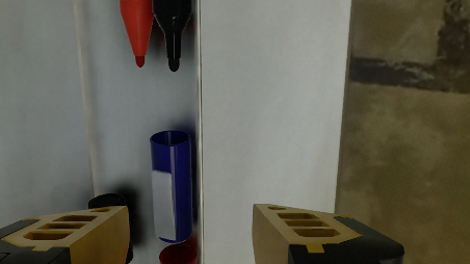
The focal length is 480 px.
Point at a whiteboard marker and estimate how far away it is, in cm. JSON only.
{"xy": [170, 6], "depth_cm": 16.7}
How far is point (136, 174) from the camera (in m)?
0.21
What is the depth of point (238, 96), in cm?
41.4
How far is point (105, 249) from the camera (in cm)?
13.8
